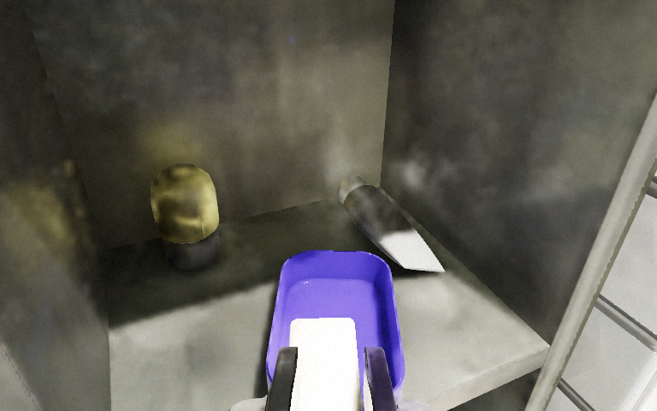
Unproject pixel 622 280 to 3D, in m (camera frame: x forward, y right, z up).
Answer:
(0.232, 0.156, -0.040)

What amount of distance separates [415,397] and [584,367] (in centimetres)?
11.8

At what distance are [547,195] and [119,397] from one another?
24.8 centimetres

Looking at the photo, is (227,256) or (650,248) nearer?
(650,248)

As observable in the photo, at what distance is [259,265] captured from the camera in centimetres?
31.5

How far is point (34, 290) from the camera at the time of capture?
148 mm

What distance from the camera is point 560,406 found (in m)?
0.293

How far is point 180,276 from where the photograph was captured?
30.4 cm

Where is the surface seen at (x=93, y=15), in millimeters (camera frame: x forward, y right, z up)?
(253, -135, 109)

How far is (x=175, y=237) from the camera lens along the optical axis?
288 millimetres

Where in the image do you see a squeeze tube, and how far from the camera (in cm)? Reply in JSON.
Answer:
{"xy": [411, 251], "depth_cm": 30.2}

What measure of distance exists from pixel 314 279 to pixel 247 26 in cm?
17.4

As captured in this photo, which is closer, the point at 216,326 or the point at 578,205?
the point at 578,205

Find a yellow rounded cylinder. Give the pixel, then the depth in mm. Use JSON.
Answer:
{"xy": [172, 205], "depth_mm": 276}

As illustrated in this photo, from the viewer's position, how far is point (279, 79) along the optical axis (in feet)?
1.041

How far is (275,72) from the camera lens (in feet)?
1.029

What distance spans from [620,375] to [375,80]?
25.5cm

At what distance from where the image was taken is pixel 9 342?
119 mm

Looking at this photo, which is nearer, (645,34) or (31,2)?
(645,34)
